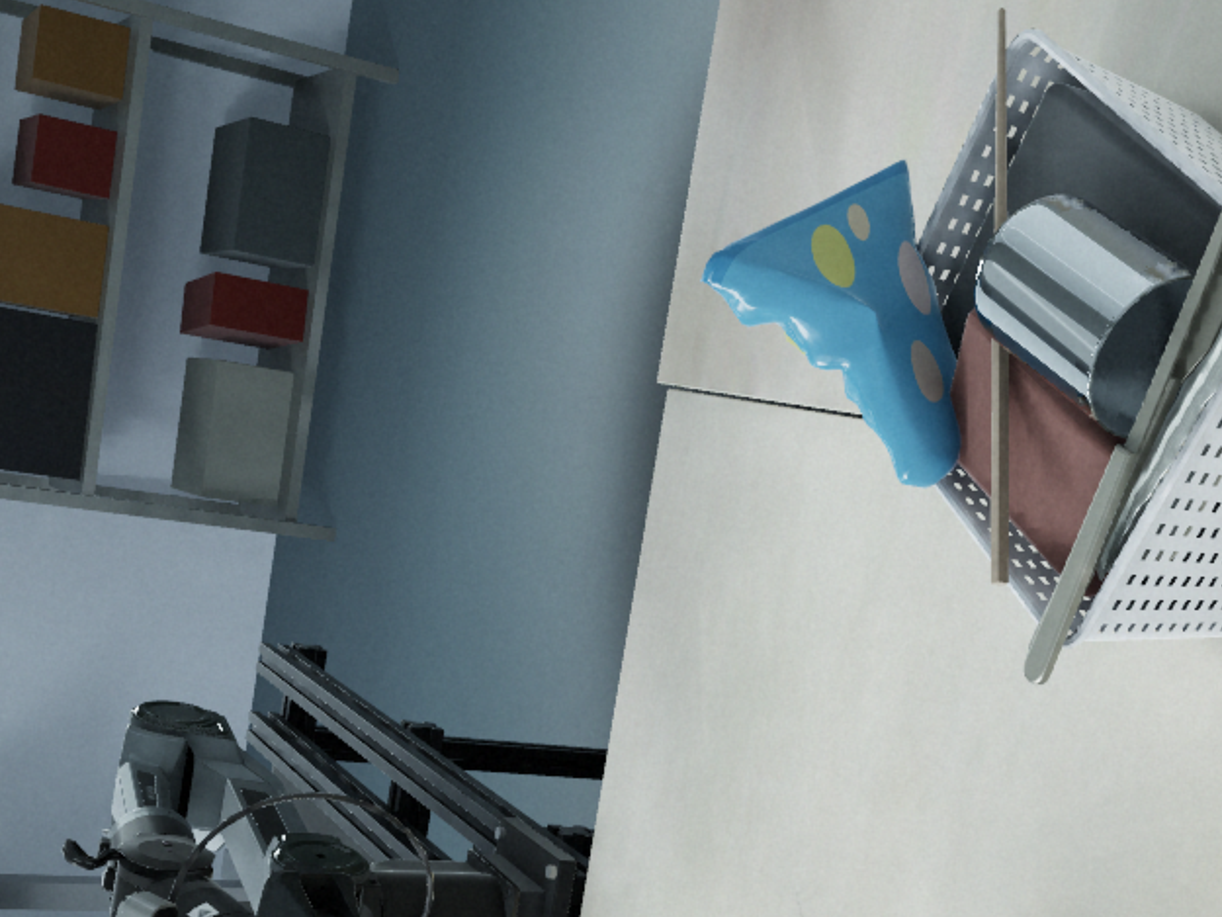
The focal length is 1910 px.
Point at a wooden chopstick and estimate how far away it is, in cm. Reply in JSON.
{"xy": [1000, 429], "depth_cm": 74.1}
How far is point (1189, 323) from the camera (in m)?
0.664
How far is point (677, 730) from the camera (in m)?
1.183
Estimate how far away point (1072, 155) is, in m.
0.767
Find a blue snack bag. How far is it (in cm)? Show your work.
Location: (829, 294)
Opposite edges: (799, 211), (932, 484)
Span in pixels = sqrt((932 - 799)^2 + (484 - 211)^2) = 304 px
True span: about 12.6 cm
Distance = focal length * true span / span in pixels = 1910 * 12.6 / 304 = 79.2 cm
